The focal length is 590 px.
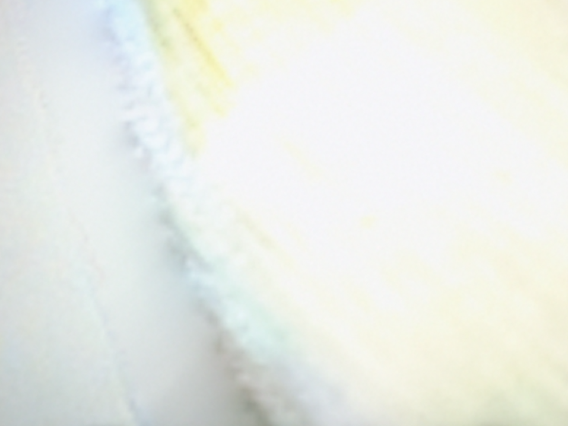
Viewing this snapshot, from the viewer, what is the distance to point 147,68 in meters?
0.12

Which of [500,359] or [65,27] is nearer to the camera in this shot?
[500,359]

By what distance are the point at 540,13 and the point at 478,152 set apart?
2.9 centimetres

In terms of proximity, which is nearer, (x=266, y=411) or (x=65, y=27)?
(x=266, y=411)

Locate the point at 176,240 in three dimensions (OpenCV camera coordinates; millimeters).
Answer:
(-20, 5, 109)

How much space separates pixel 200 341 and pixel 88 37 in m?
0.07

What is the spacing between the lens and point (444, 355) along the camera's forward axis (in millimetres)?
100

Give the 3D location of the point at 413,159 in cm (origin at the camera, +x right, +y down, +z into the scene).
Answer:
(2.3, -1.0, 10.6)

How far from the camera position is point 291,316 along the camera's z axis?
0.10 meters

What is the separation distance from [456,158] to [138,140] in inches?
2.35

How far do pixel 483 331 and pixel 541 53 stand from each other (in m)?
0.05

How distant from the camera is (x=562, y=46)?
107mm

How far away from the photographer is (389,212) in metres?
0.10

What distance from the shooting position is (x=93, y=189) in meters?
0.11

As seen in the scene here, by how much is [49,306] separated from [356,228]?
0.06 m

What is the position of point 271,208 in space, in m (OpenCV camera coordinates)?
(-0.002, -0.001, 0.107)

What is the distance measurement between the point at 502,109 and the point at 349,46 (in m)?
0.03

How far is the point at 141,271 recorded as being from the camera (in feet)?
0.36

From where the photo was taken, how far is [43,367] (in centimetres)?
10.8

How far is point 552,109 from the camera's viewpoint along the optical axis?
10.5cm
